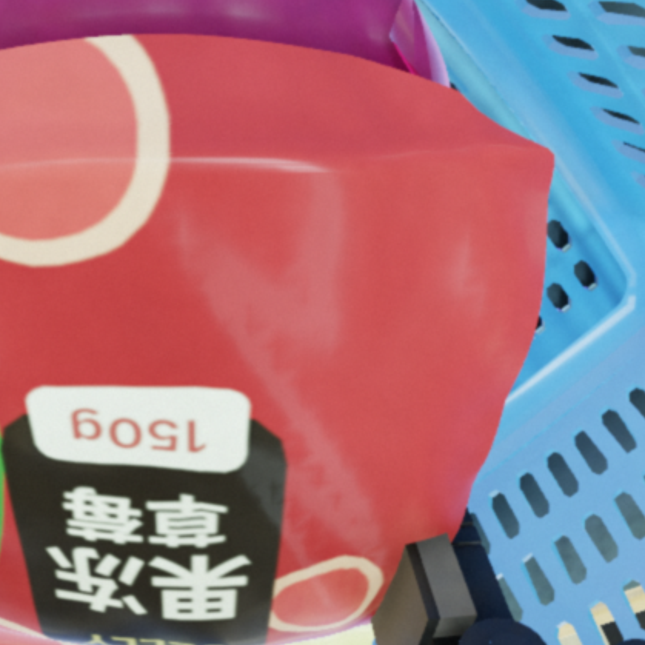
Between the spot at (96, 180) and the spot at (122, 630), the one that lies farther from the camera is the spot at (122, 630).
Looking at the spot at (194, 471) and the spot at (82, 176), the camera sits closer to the spot at (82, 176).
From the viewpoint of this photo, the red pouch at (173, 424) is 7.9 centimeters away.
In the real scene, the red pouch at (173, 424) and the spot at (194, 471) are separated by 0.7 centimeters, point to point.
The spot at (630, 237) is at a depth of 14.6 centimeters.
Measured point to point, the spot at (82, 176) and the spot at (533, 444) are 12.5 centimeters apart.
Of the spot at (533, 444) and the spot at (488, 48), the one sitting further away is the spot at (533, 444).
